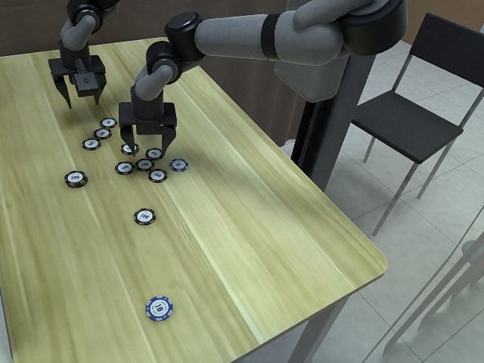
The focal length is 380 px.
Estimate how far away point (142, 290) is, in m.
0.595
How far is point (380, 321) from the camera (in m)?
1.429
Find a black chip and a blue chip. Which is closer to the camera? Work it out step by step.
Black chip: pixel (76, 180), depth ≈ 73.5 cm
Blue chip: pixel (178, 165), depth ≈ 81.2 cm
Comparison: 73.5 < 81.2
Closer: black chip
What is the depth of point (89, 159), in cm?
79.5
